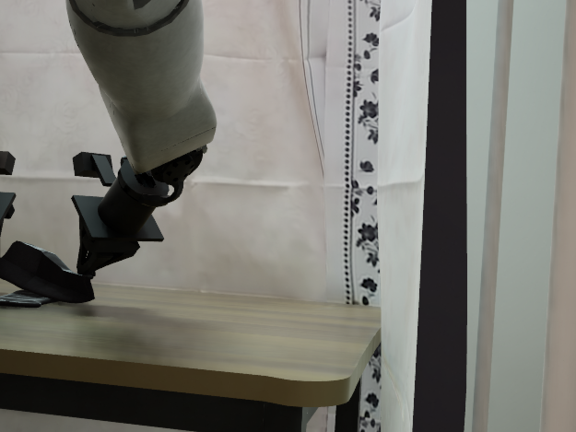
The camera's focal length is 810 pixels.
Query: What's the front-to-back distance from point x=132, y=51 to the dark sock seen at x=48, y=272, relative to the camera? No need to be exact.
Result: 42 centimetres
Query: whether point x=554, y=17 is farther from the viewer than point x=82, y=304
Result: yep
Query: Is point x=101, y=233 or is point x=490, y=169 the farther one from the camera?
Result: point x=490, y=169
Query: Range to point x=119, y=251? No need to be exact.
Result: 96 centimetres
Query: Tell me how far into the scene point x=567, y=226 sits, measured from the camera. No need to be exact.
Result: 44 centimetres
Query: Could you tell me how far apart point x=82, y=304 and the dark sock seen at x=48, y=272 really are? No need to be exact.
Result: 6 centimetres
